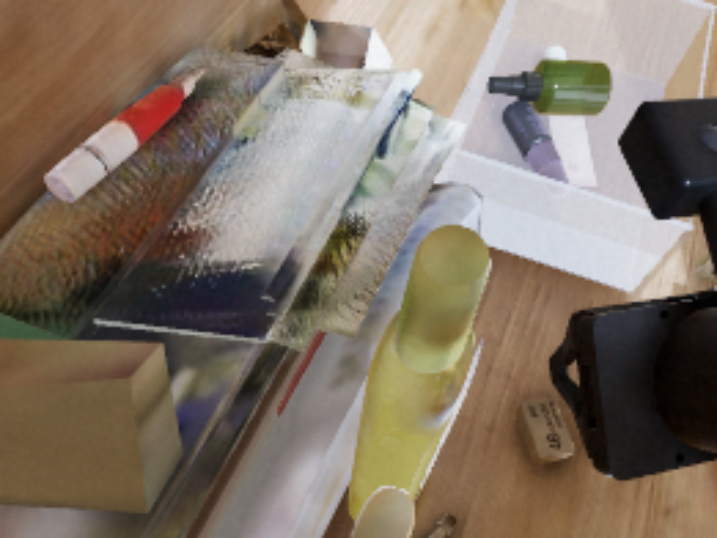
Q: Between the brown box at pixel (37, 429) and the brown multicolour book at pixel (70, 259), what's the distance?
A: The distance is about 97 millimetres.
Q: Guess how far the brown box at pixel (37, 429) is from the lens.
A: Maybe 156 millimetres.
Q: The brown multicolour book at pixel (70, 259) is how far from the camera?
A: 239 millimetres, roughly.
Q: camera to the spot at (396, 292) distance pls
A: The camera is 244 millimetres from the spot at (396, 292).
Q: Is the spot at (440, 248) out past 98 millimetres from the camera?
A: yes
